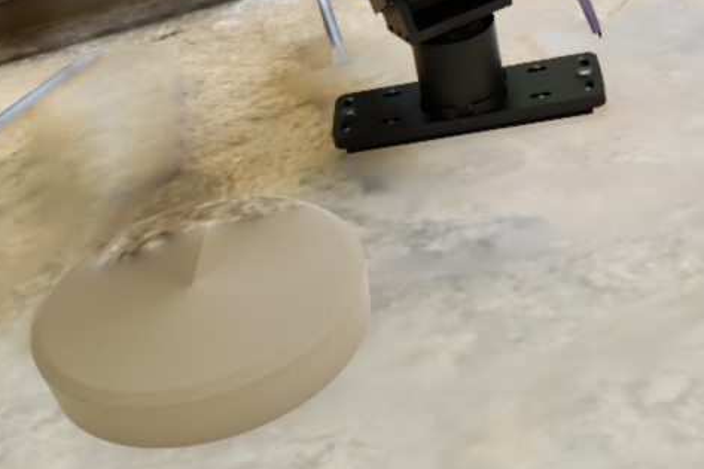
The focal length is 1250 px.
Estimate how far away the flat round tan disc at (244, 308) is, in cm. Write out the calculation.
Actual span ≈ 20.4 cm
Endpoints: (41, 376), (365, 268)
Span in the image = sqrt((365 - 41)^2 + (376 - 268)^2) = 342 px
Distance from the camera = focal length * actual span / span in the image = 1250 * 20.4 / 342 = 74.6 cm
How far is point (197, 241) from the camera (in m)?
0.822
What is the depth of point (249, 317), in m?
0.736
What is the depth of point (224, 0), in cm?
125.7
